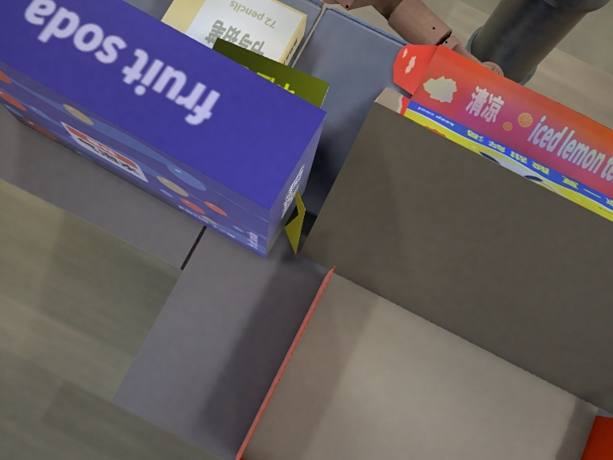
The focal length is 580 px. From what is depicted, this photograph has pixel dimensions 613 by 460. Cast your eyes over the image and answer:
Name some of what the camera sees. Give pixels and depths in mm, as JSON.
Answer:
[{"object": "blue carton", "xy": [89, 69], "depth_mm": 535}]

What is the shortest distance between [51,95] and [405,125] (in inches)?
13.72

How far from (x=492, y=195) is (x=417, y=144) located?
0.320 ft

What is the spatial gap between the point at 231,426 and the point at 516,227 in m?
0.418

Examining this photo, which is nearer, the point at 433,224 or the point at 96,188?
the point at 433,224

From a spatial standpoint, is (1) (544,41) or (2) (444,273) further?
(1) (544,41)

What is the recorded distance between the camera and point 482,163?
1.964 ft

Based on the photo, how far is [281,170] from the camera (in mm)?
530

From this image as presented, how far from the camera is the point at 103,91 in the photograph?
53.2cm

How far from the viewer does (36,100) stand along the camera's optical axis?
1.987ft

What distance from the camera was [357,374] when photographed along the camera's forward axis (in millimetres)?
751

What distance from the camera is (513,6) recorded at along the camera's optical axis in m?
1.176

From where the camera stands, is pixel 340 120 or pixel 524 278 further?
pixel 340 120

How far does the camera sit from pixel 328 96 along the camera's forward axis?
2.747 feet

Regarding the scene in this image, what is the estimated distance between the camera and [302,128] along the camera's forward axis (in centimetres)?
54.1

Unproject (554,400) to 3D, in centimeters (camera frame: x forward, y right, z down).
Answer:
(76.7, 32.7, 22.5)

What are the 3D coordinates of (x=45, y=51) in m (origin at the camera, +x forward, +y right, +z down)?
(0.535, -0.241, -0.164)

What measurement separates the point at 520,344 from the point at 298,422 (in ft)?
0.983
